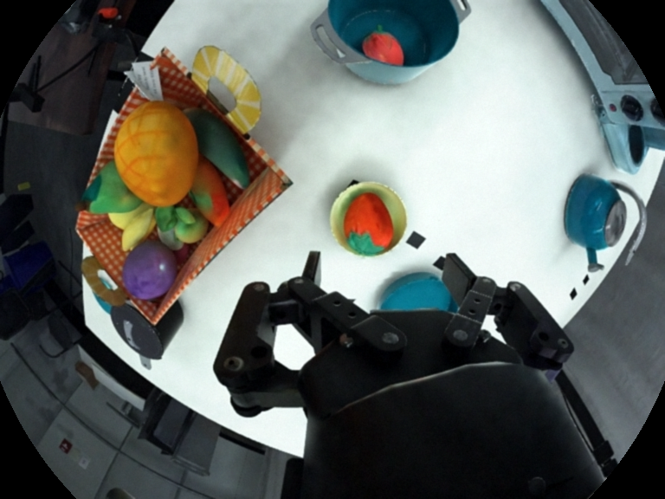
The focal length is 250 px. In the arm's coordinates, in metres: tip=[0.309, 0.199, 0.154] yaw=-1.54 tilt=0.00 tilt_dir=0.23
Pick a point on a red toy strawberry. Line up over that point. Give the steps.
Red toy strawberry: at (364, 236)
Where the gripper would land: (373, 230)
Offset right in the image ≈ -0.008 m
Offset up in the image ≈ -0.006 m
Image right, in the arm's axes = (cos(yaw), sin(yaw)) = (cos(-1.54), sin(-1.54)) = (0.031, -1.000)
Image up, in the arm's axes = (-sin(yaw), cos(yaw)) = (1.000, 0.031)
Move = offset right × image right + offset up × image up = -0.008 × (0.031, -1.000) + (-0.006) × (1.000, 0.031) = (-0.006, 0.008) m
New position = tip + move = (0.309, 0.199) + (-0.006, 0.008) = (0.303, 0.207) m
Length of the move = √((-0.006)² + 0.008²) = 0.010 m
Lined up before moving (within 0.02 m)? 0.010 < 0.02, so yes
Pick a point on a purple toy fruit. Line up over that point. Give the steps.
Purple toy fruit: at (148, 259)
Where the gripper would land: (373, 230)
Offset right in the image ≈ -0.240 m
Offset up in the image ≈ -0.022 m
Image right, in the arm's axes = (cos(yaw), sin(yaw)) = (cos(-1.54), sin(-1.54)) = (0.031, -1.000)
Image up, in the arm's axes = (-sin(yaw), cos(yaw)) = (1.000, 0.031)
Move = offset right × image right + offset up × image up = -0.240 × (0.031, -1.000) + (-0.022) × (1.000, 0.031) = (-0.029, 0.239) m
New position = tip + move = (0.309, 0.199) + (-0.029, 0.239) = (0.280, 0.438) m
Length of the move = √((-0.029)² + 0.239²) = 0.241 m
Lined up before moving (within 0.02 m)? 0.241 ≥ 0.02, so no
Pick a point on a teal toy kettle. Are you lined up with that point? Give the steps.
Teal toy kettle: at (596, 190)
Where the gripper would land: (373, 230)
Offset right in the image ≈ 0.337 m
Offset up in the image ≈ 0.071 m
Image right, in the arm's axes = (cos(yaw), sin(yaw)) = (cos(-1.54), sin(-1.54)) = (0.031, -1.000)
Image up, in the arm's axes = (-sin(yaw), cos(yaw)) = (1.000, 0.031)
Move = offset right × image right + offset up × image up = 0.337 × (0.031, -1.000) + 0.071 × (1.000, 0.031) = (0.081, -0.335) m
New position = tip + move = (0.309, 0.199) + (0.081, -0.335) = (0.390, -0.136) m
Length of the move = √(0.081² + (-0.335)²) = 0.345 m
Lined up (within 0.02 m)? 0.345 ≥ 0.02, so no
